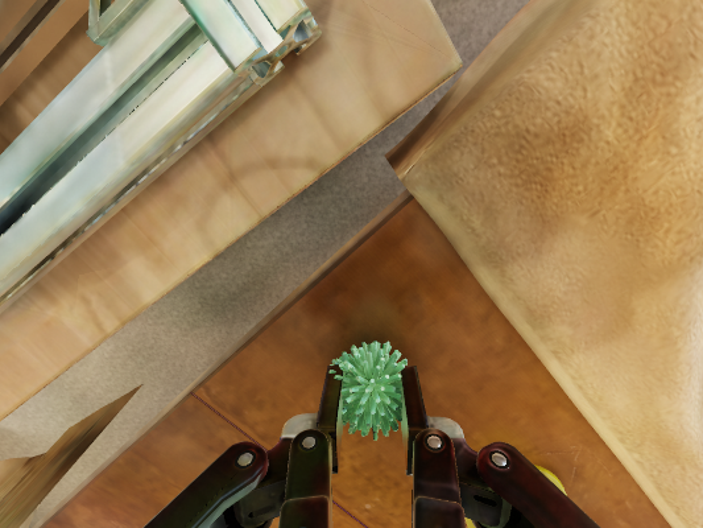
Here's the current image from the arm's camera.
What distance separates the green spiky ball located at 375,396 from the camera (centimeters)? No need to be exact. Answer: Roughly 14 cm from the viewpoint.
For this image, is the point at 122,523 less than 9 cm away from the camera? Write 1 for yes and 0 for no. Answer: 0
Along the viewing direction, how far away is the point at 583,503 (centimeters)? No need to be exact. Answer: Depth: 20 cm.
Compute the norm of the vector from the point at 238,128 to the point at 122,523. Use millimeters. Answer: That's roughly 250 mm.
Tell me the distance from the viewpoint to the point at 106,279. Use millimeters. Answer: Somewhere near 219 mm.
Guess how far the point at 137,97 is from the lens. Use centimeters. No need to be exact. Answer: Roughly 16 cm.
